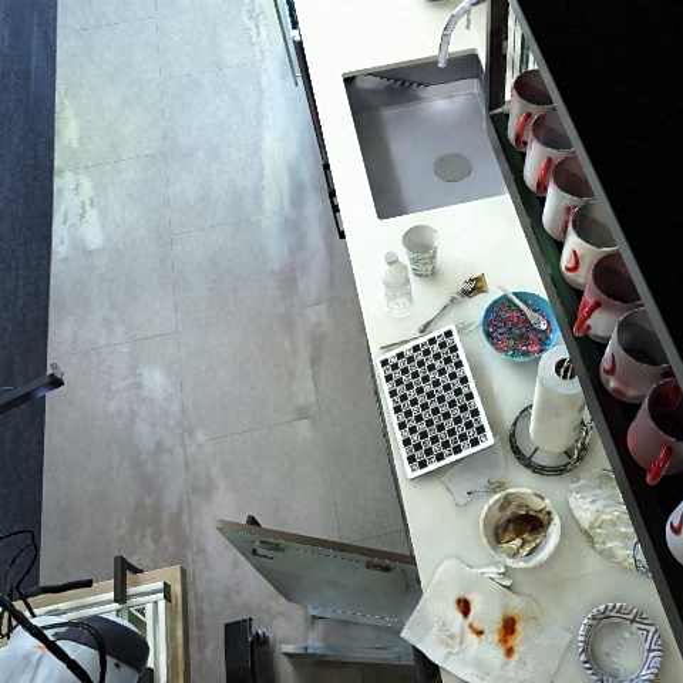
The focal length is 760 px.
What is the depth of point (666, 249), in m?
0.714
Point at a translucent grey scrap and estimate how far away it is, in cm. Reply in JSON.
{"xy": [478, 478], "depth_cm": 157.9}
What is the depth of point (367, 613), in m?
2.108
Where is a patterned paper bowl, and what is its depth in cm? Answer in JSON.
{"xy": [622, 626], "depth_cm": 142.6}
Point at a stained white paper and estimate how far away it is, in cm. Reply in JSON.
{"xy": [495, 618], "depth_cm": 143.5}
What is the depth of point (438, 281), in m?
1.833
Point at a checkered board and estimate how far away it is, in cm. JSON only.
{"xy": [437, 438], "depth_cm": 159.1}
